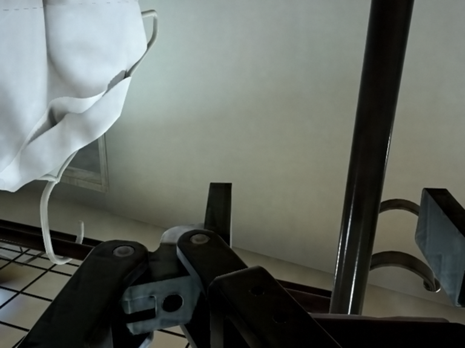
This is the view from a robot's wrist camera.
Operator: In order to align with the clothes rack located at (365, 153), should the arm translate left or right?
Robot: right
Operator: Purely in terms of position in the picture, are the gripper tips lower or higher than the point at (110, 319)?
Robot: higher
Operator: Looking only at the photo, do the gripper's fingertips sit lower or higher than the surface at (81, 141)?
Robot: lower
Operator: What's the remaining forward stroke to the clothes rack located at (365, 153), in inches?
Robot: 2.9
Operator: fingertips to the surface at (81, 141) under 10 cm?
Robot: no
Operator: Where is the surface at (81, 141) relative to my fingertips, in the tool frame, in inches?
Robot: left: 7.4, down: 2.9 and forward: 11.3
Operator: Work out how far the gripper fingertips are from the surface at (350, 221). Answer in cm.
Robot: 9.3
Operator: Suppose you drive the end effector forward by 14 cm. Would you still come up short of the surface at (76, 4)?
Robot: yes
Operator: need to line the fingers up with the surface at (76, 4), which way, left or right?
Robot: left
